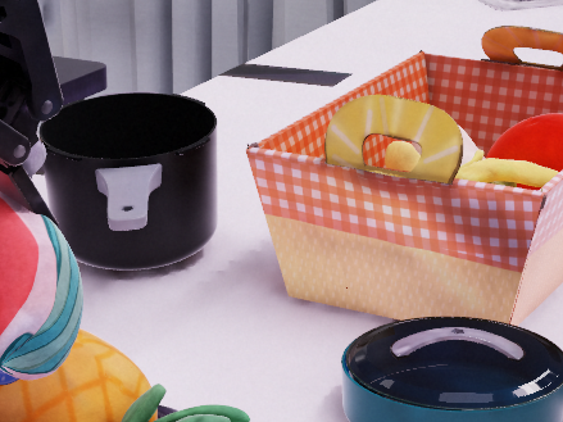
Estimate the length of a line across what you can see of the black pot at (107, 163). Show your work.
Real size ~ 10.8 cm
Edges: (46, 183), (217, 177)
Apparent size = sqrt((217 - 46)**2 + (183 - 177)**2) = 171 px
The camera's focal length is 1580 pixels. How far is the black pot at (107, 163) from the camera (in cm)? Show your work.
Distance from the camera = focal length * real size / apparent size = 1580 * 10.8 / 171 = 99.8 cm
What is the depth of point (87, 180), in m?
0.966
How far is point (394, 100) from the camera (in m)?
0.873
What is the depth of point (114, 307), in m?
0.951
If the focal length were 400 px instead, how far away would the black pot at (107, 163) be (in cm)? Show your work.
Distance from the camera = focal length * real size / apparent size = 400 * 10.8 / 171 = 25.3 cm
